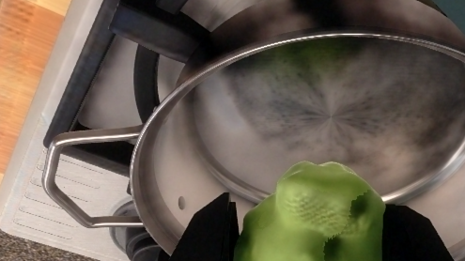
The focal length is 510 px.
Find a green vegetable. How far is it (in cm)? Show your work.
Location: (306, 227)
Edge pixels: (234, 249), (382, 257)
Size in pixels = sqrt((382 - 234)^2 + (257 - 249)^2) = 148 px
Actual size ≈ 3.1 cm
Distance = focal length * actual size / size in pixels = 510 * 3.1 / 148 = 10.7 cm
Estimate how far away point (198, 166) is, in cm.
15.4
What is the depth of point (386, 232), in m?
0.103
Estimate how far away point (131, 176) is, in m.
0.116
